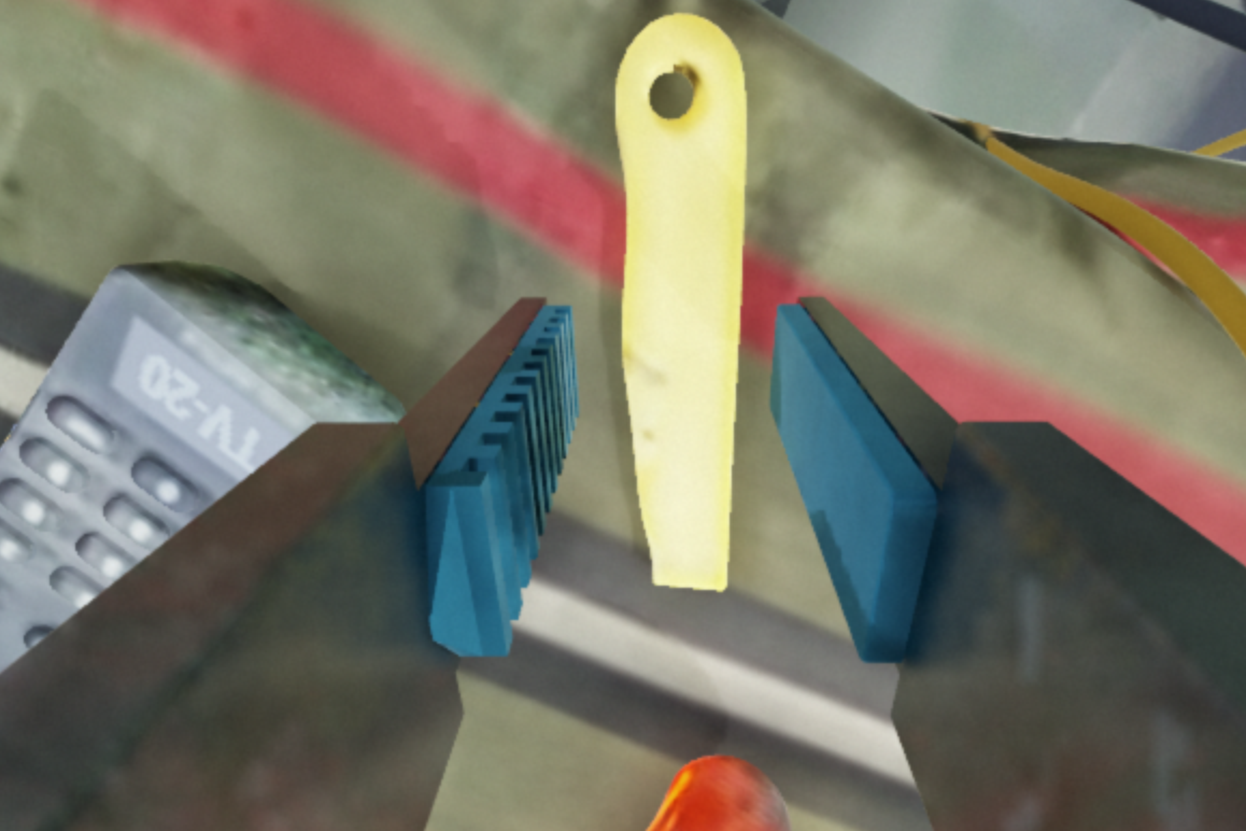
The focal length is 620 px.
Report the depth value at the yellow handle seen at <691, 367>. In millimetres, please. 97
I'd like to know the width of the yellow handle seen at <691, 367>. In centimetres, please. 1.8
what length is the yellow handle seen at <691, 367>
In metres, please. 0.087
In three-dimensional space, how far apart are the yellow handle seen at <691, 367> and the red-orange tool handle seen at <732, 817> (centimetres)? 7.4
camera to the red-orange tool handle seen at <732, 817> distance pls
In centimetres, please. 10.2
